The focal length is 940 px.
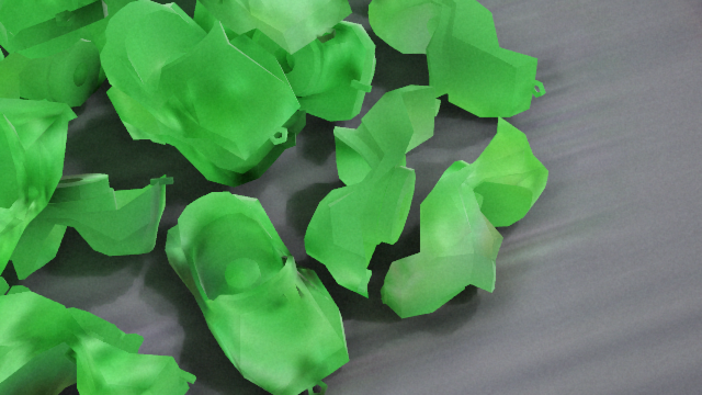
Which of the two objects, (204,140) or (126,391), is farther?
(204,140)

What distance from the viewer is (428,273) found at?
22.7cm

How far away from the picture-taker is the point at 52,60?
0.272m

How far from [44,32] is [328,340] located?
10.7 centimetres

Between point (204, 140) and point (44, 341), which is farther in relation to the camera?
point (204, 140)

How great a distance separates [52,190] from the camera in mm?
231

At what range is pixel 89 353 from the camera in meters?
0.214

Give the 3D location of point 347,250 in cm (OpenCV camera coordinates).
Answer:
(-0.1, 1.3, 23.0)

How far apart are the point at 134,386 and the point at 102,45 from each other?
0.450 feet

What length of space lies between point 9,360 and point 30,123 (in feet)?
0.185

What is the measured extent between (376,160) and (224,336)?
2.33 inches

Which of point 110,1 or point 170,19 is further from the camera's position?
point 110,1

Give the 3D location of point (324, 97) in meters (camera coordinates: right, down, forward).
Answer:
(-0.008, -0.030, 0.283)

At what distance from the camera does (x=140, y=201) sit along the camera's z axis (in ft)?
0.777

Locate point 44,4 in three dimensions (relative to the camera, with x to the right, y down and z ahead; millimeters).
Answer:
(-84, -53, 257)

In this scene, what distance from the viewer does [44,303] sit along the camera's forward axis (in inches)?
8.67

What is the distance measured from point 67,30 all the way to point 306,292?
92 millimetres

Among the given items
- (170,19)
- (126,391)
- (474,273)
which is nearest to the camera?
(126,391)

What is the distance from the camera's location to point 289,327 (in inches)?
9.02

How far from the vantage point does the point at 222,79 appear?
240 millimetres

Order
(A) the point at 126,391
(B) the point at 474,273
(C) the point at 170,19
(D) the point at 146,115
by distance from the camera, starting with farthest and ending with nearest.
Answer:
(D) the point at 146,115 > (C) the point at 170,19 > (B) the point at 474,273 > (A) the point at 126,391

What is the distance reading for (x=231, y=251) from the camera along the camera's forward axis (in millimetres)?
255

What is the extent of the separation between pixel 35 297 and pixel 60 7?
3.41 inches
